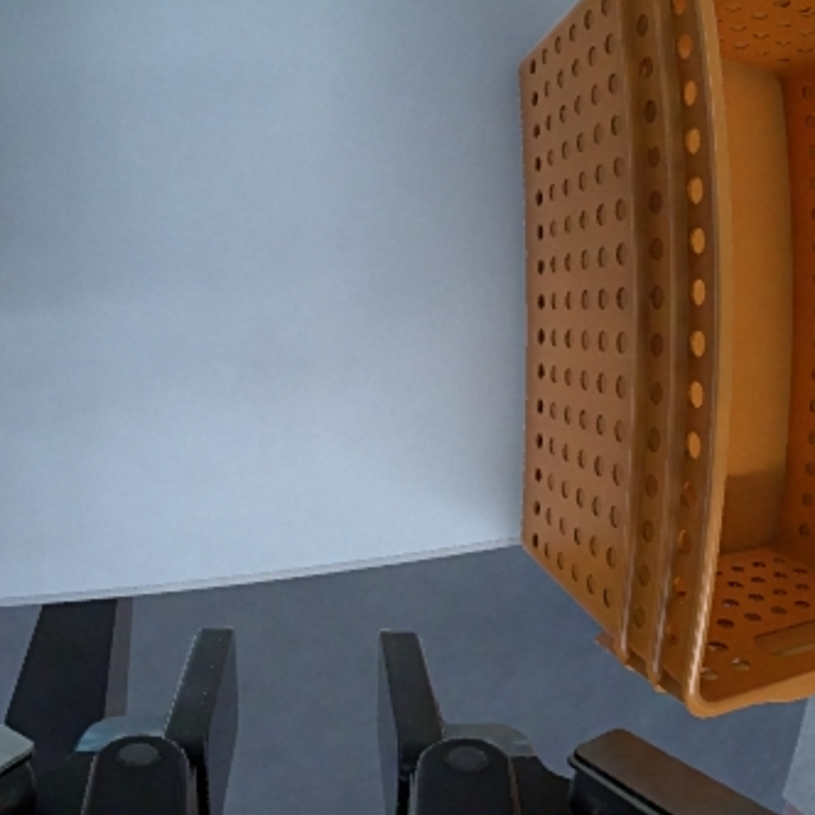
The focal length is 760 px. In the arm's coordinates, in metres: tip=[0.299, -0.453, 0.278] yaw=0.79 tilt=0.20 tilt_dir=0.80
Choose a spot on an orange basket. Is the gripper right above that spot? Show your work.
Orange basket: at (740, 212)
Where the gripper would land: (219, 438)
Offset right in the picture ~ 0.247 m
Offset up in the picture ~ 0.111 m
Picture right, in the arm's axes = (cos(yaw), sin(yaw)) = (cos(0.79), sin(0.79)) = (0.704, 0.710)
Picture up, in the arm's axes = (-sin(yaw), cos(yaw)) = (-0.710, 0.704)
Move = offset right * picture right + offset up * picture up = 0.247 * (0.704, 0.710) + 0.111 * (-0.710, 0.704) = (0.095, 0.254) m
Goal = tip + move = (0.299, -0.453) + (0.095, 0.254) = (0.394, -0.199) m
Distance to move = sqrt(0.095**2 + 0.254**2) = 0.271 m
Lined up (within 0.02 m)? 0.271 >= 0.02, so no
